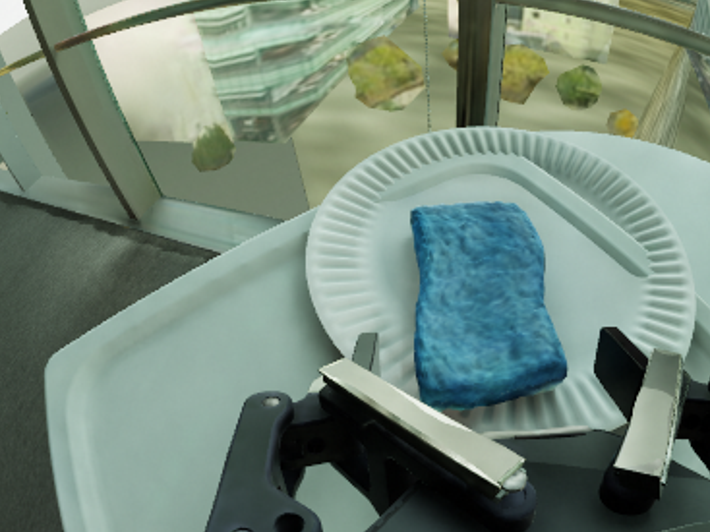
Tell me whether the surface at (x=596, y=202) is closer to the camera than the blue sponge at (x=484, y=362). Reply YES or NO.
NO
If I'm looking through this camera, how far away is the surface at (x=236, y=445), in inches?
3.5 inches
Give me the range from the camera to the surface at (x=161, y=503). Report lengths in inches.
6.0 inches
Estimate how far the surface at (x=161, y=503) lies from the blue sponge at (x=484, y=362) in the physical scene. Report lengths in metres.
0.156 metres
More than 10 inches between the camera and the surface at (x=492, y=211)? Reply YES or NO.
NO
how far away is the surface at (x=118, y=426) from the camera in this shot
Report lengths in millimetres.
181 millimetres
